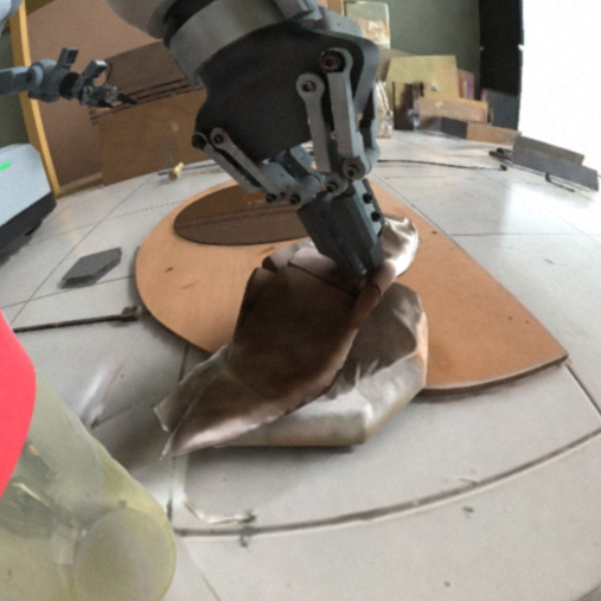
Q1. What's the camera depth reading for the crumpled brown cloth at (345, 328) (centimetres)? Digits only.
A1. 15.9

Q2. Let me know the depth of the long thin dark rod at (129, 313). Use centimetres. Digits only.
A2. 29.5

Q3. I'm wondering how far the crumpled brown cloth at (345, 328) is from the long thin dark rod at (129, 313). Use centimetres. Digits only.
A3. 23.5

